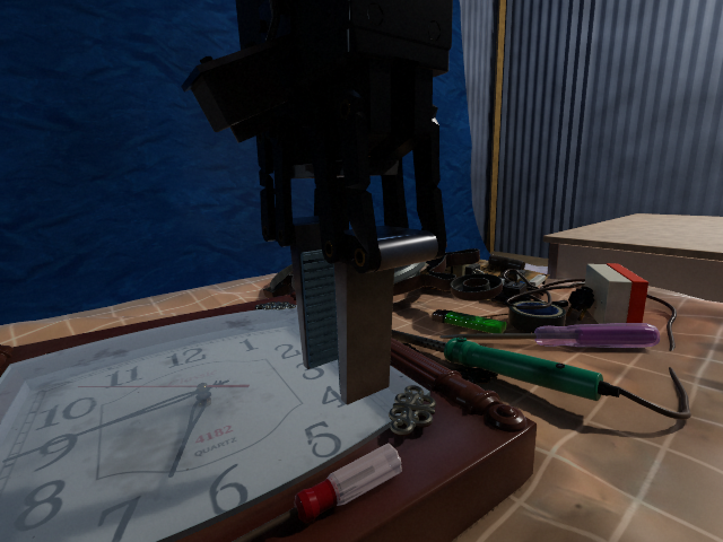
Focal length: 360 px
1. camera distance: the green lighter at 478,321 less than the purple screwdriver at 627,334? Return JSON.
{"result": false}
2. the camera and pixel 324,486 less than 9 centimeters apart? Return JSON.
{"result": false}
3. I need the actual distance from the green soldering iron at 477,358 to the green lighter at 478,321, not the on-screen one. Give it in cm. Return JSON.
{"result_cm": 9.9}
4. Distance of the green soldering iron at 477,358 from the lens (cm)? Return JSON.
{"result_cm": 30.2}
5. If I'm looking through this camera, how far away is pixel 24,148 (cm)? Return JSON.
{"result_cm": 127.2}
6. How much distance separates the camera from pixel 432,433 (cm)? Return JSON.
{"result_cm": 18.9}
